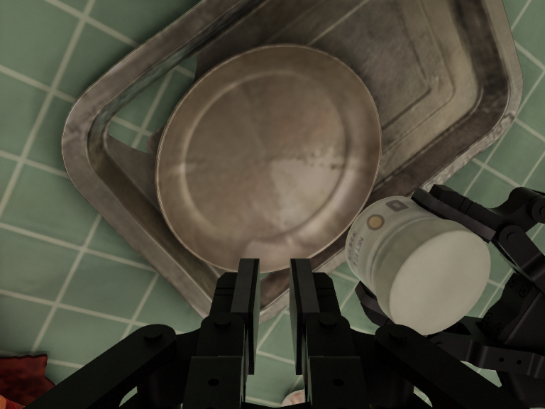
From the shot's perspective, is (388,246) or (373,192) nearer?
(388,246)

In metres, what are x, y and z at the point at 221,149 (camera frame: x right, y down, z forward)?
(-0.029, -0.031, 0.311)

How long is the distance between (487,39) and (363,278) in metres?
0.179

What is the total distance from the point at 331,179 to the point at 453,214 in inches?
4.14

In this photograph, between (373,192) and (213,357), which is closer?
(213,357)

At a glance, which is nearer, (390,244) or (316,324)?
(316,324)

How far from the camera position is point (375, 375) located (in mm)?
147

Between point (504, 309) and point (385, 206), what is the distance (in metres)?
0.086

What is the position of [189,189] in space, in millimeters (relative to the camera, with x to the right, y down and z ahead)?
(-47, -8, 314)

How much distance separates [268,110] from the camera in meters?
0.312

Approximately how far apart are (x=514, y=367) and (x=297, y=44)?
0.195 metres

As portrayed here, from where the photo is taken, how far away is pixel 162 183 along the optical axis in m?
0.296

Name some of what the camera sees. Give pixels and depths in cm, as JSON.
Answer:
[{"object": "plate", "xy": [232, 136], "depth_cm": 31.0}]

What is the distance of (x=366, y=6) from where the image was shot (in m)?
0.310

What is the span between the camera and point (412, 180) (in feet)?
1.192

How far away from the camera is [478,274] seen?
0.248 m

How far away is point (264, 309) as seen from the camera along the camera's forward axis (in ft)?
1.168

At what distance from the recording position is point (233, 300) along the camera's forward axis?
166 millimetres
